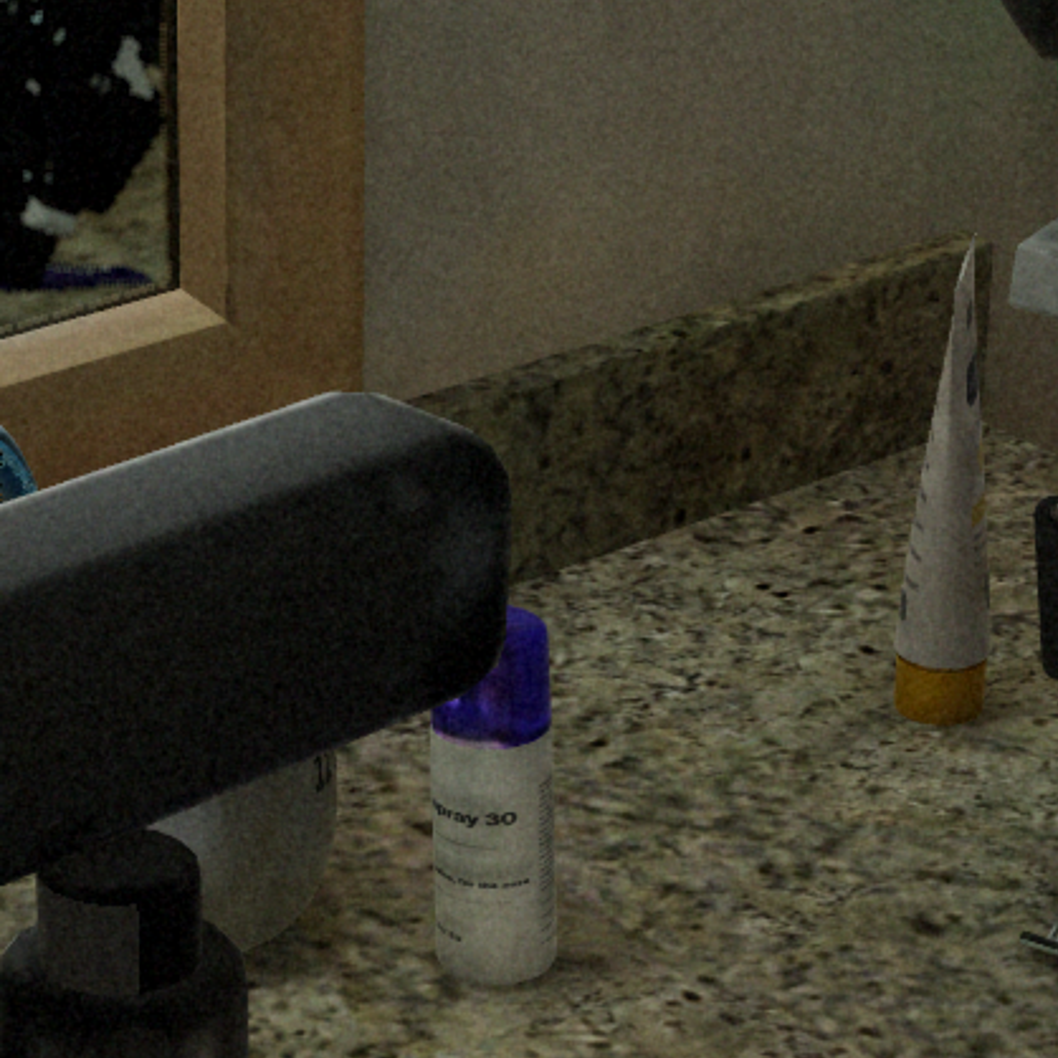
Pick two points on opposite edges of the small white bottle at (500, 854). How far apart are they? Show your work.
True size ~ 3.7 cm
Opposite edges: (432, 856), (553, 854)
Size in the image = sqrt((553 - 432)**2 + (856 - 854)**2) = 121 px
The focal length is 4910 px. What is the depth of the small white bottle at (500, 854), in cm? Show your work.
Depth = focal length * true size / size in the image = 4910 * 3.7 / 121 = 150.1 cm
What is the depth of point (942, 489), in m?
1.63
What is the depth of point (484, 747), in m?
1.47
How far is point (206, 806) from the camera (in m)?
1.47
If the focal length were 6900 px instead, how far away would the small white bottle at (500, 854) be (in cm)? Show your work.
Depth = focal length * true size / size in the image = 6900 * 3.7 / 121 = 211.0 cm
